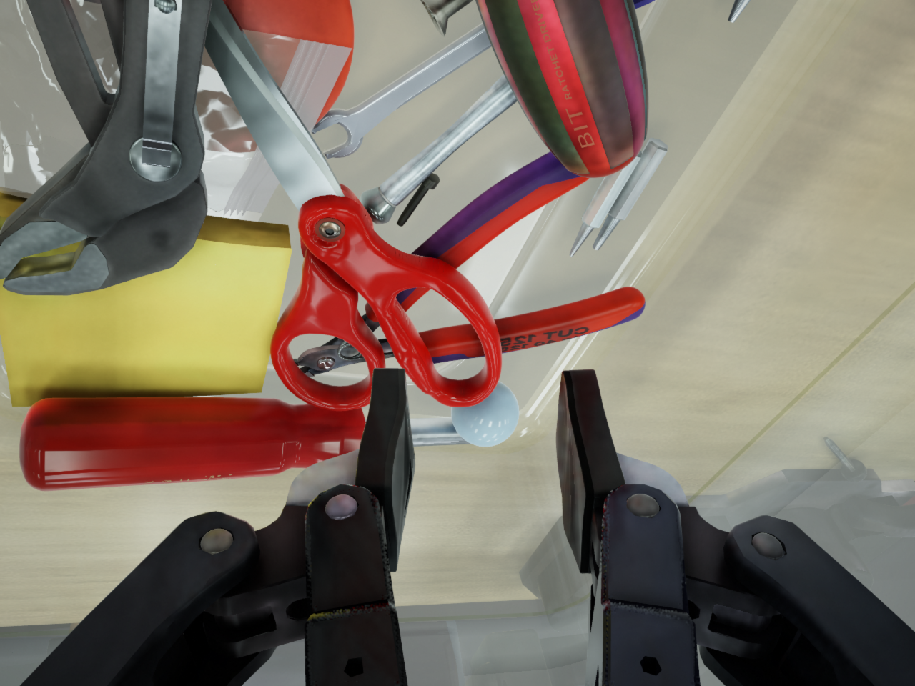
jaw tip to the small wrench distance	8.8 centimeters
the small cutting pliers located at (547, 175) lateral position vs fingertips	2.0 centimeters to the right
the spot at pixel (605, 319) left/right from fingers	4.7 centimeters to the right
